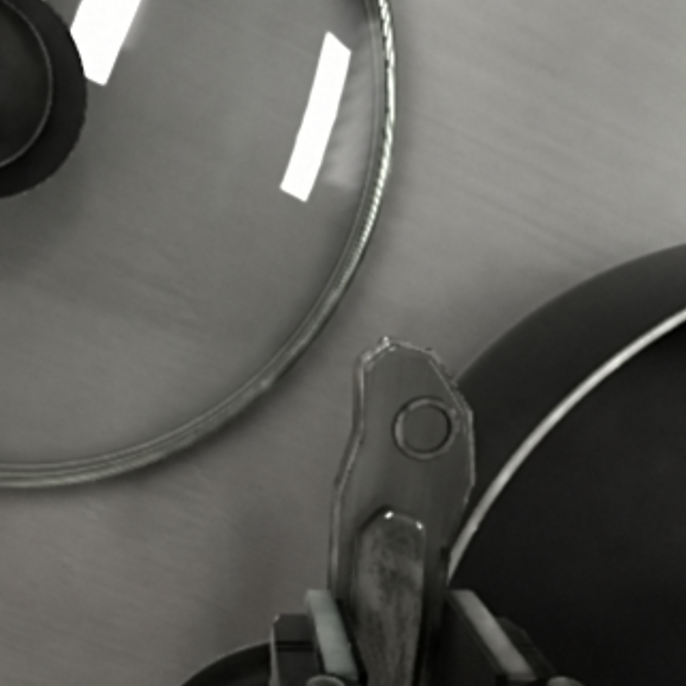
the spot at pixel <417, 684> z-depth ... 0.159 metres
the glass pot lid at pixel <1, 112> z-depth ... 0.215 metres
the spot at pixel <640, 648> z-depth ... 0.324 metres
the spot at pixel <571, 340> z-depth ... 0.225 metres
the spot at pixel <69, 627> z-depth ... 0.293 metres
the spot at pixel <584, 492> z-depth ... 0.313 metres
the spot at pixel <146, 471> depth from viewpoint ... 0.291 metres
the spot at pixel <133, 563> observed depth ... 0.294 metres
